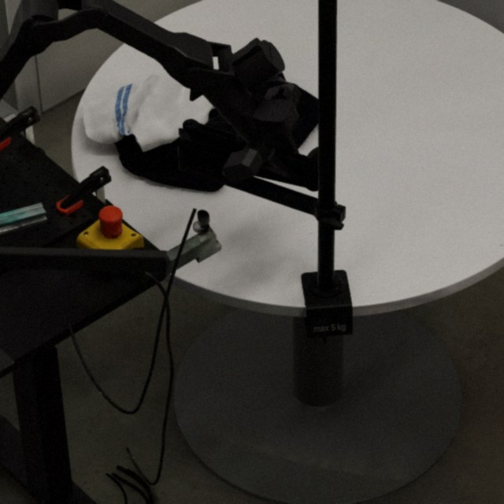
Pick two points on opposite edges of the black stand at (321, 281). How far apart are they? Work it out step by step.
True size ≈ 7.7 cm
Edge pixels: (301, 283), (347, 280)
Size in the image = √((347 − 301)² + (283 − 280)²) = 46 px
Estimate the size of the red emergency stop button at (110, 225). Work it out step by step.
True size ≈ 5.0 cm
Edge pixels: (110, 205), (110, 237)
Size in the image = 237 − 205 = 32 px
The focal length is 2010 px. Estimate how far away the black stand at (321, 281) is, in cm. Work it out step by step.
Distance = focal length × true size ÷ size in the image = 2010 × 7.7 ÷ 46 = 336.5 cm
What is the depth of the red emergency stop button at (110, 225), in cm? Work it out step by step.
Distance = focal length × true size ÷ size in the image = 2010 × 5.0 ÷ 32 = 314.1 cm
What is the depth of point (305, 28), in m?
3.85
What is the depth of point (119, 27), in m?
3.02
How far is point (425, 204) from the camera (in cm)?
348.4
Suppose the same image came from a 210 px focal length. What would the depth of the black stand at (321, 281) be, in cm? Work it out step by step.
Distance = focal length × true size ÷ size in the image = 210 × 7.7 ÷ 46 = 35.2 cm
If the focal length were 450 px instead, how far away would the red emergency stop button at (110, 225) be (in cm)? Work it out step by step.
Distance = focal length × true size ÷ size in the image = 450 × 5.0 ÷ 32 = 70.3 cm
